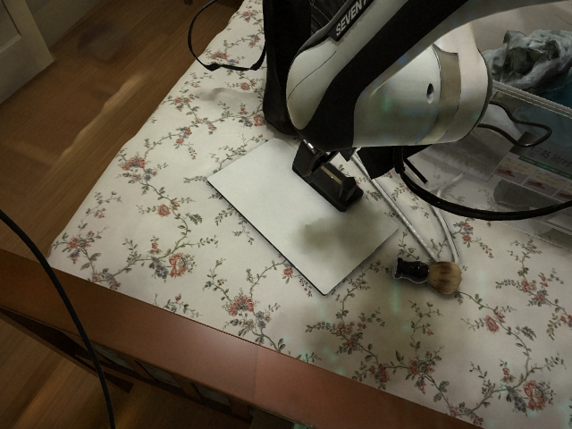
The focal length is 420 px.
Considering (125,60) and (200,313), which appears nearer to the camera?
(200,313)

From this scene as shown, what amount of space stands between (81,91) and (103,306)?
69.44 inches

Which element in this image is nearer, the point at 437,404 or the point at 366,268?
the point at 437,404

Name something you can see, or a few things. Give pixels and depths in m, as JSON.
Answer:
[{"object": "clothes hanger", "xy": [374, 181], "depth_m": 0.793}, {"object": "shaving brush", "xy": [433, 273], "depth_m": 0.665}]

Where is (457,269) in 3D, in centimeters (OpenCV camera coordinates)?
(27.1, 8.7, 65.9)

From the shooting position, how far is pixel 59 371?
4.282 feet

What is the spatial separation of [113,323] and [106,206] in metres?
0.276

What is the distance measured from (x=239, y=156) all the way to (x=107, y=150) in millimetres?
1196

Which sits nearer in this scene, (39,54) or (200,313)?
(200,313)

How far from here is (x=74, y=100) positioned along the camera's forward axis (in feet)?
6.311

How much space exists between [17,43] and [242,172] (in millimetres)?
1671

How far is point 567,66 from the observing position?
0.661 metres

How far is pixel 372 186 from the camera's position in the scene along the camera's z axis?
2.631 feet

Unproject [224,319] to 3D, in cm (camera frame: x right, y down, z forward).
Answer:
(-9.2, 15.8, 62.6)

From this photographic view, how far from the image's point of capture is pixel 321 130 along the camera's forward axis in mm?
341

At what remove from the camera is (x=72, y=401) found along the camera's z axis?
49.70 inches

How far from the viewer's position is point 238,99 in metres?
0.881

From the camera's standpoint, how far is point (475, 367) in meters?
0.609
